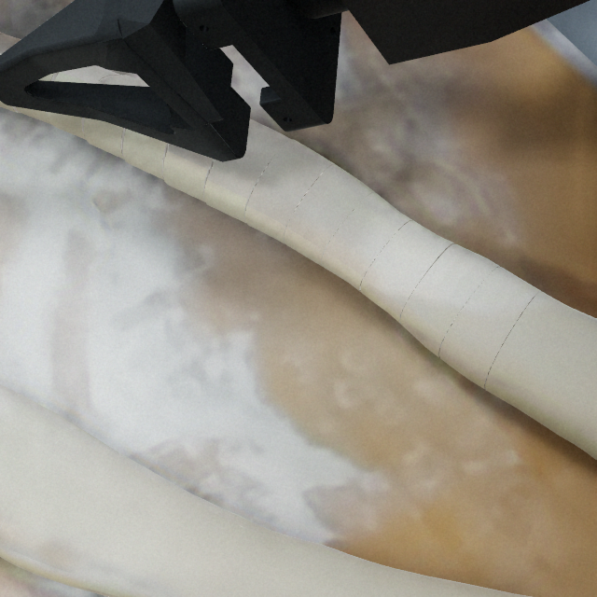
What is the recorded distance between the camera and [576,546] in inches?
13.95

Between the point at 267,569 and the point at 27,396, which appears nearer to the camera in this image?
the point at 267,569

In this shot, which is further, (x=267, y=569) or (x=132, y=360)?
(x=132, y=360)

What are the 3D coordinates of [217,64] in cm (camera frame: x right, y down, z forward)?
(-2.2, -6.5, 34.0)

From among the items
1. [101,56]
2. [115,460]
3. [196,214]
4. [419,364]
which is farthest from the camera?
[196,214]

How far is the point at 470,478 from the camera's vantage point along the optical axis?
14.34 inches

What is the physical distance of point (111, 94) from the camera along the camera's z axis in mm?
366

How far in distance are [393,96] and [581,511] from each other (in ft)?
0.497

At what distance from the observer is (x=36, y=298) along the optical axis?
0.396 metres

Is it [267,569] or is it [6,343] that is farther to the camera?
[6,343]

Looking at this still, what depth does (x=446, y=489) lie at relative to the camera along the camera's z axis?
363mm

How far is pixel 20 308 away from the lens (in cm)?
39.5

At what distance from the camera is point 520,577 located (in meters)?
0.352

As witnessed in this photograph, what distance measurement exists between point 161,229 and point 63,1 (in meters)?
0.100

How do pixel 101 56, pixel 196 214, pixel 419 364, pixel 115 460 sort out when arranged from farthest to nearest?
pixel 196 214 → pixel 419 364 → pixel 115 460 → pixel 101 56

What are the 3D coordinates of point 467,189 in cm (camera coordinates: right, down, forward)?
(5.5, -3.5, 40.0)

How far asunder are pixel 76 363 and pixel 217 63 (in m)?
0.108

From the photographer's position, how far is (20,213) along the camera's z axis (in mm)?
408

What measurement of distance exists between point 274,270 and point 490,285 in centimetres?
7.2

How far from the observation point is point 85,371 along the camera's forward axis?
385mm

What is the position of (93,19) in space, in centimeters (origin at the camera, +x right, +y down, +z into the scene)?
(-5.3, -7.2, 31.5)

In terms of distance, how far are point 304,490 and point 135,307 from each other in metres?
0.081

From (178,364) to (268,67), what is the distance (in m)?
0.106
